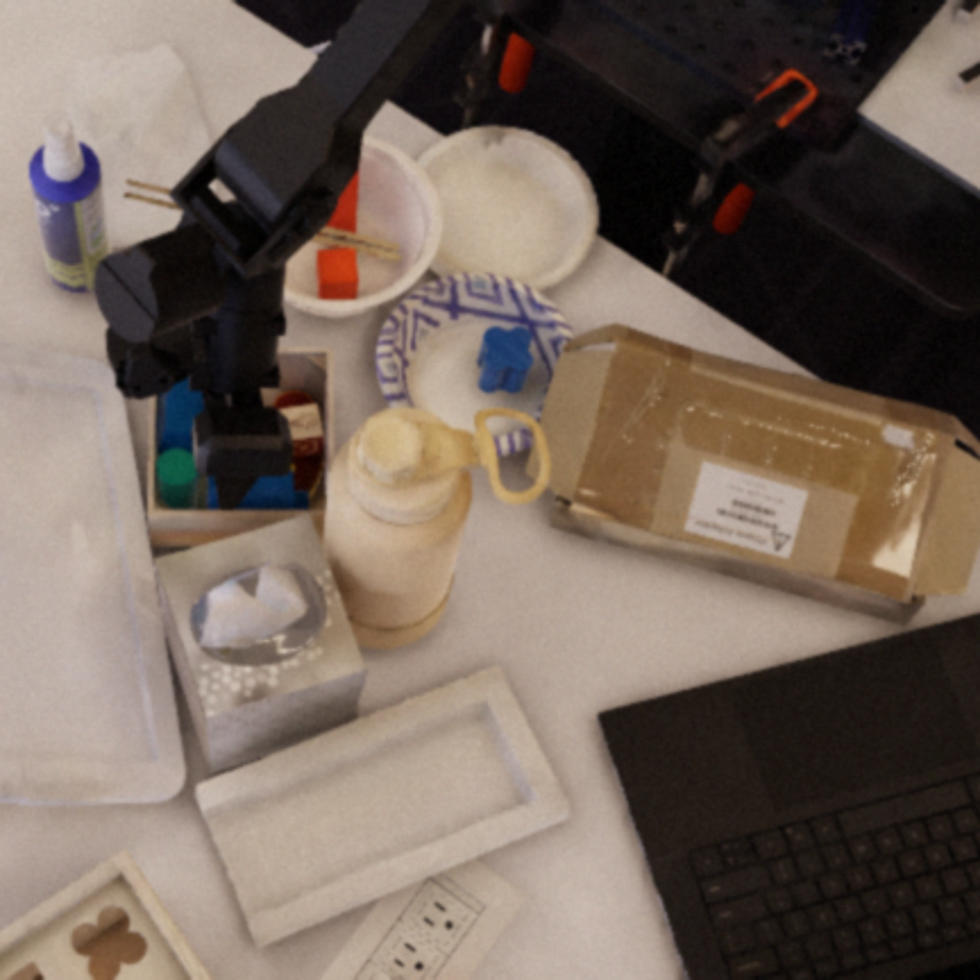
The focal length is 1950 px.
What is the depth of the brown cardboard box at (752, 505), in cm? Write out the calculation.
Physical size ≈ 15.0 cm
Edge pixels: (733, 578), (789, 374)
Size in the image = √((789 - 733)² + (578 - 374)²) = 212 px
Distance from the camera = focal length · physical size / size in the image = 1950 · 15.0 / 212 = 138.0 cm
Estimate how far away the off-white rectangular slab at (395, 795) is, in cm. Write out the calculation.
Physical size ≈ 22.7 cm
Edge pixels: (224, 867), (535, 737)
Size in the image = √((535 - 224)² + (867 - 737)²) = 337 px
Distance from the camera = focal length · physical size / size in the image = 1950 · 22.7 / 337 = 131.4 cm
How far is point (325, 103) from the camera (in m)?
1.162
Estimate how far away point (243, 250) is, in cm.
119.2
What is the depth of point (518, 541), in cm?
141.5
